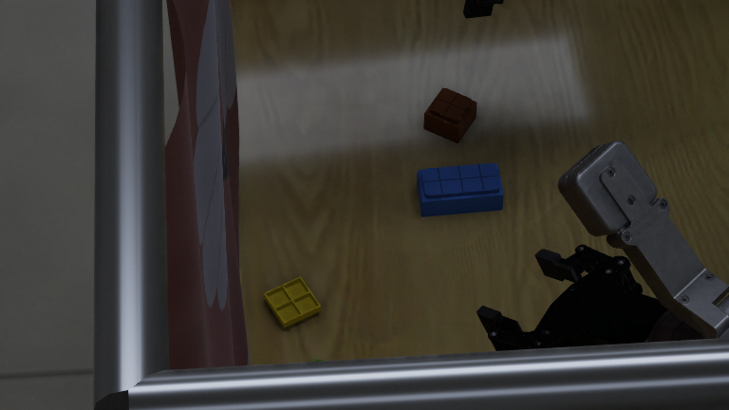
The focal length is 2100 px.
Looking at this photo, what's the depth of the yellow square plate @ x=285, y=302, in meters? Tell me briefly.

Roughly 1.57 metres from the viewpoint.

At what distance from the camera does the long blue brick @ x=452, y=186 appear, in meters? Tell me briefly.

1.61 metres from the camera.

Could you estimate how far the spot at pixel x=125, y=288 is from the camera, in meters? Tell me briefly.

About 0.50 metres.

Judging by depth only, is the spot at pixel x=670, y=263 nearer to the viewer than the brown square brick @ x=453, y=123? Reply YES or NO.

YES

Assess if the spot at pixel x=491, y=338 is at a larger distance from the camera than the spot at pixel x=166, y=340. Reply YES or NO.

YES

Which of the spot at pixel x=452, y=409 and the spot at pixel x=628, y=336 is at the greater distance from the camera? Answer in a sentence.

The spot at pixel x=628, y=336 is the more distant one.

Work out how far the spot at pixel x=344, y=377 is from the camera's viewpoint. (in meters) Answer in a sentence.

It's about 0.48 metres away.

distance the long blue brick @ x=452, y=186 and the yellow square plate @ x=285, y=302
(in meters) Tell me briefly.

roughly 0.16 metres

